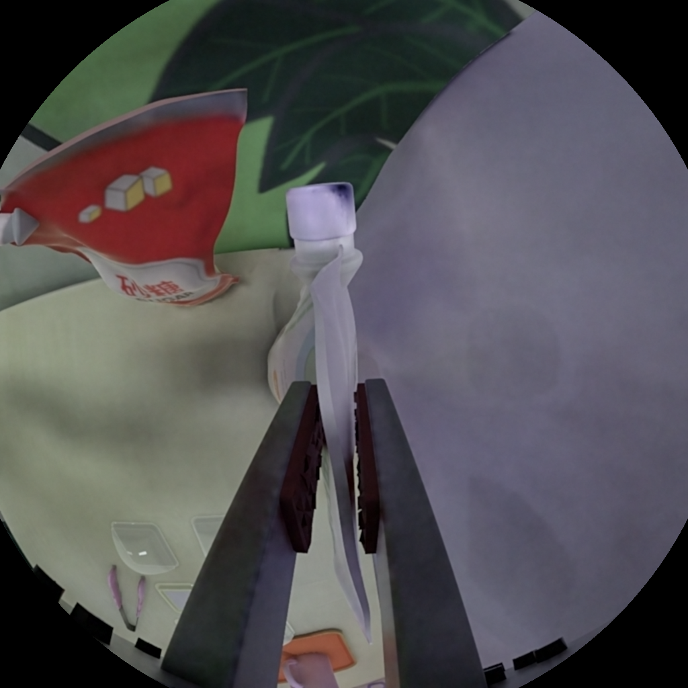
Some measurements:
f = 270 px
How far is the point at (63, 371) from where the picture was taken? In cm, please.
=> approx. 16.6 cm
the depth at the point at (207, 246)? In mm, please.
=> approx. 104 mm
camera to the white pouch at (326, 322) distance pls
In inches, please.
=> approx. 1.7 in
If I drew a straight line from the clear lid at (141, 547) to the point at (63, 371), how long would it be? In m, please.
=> approx. 0.202 m
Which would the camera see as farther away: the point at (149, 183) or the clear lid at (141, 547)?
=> the clear lid at (141, 547)
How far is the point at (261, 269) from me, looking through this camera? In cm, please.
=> approx. 23.7 cm
